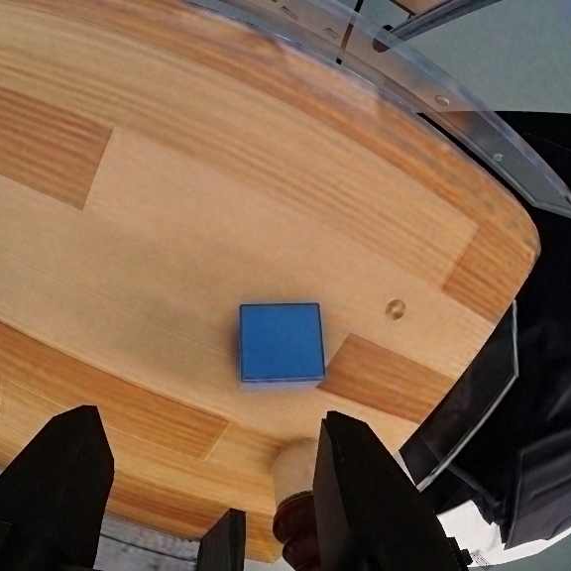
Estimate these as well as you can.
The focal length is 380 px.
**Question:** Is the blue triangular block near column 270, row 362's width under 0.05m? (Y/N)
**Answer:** Y

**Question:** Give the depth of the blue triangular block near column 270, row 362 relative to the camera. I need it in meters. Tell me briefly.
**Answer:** Looks like 0.128m.

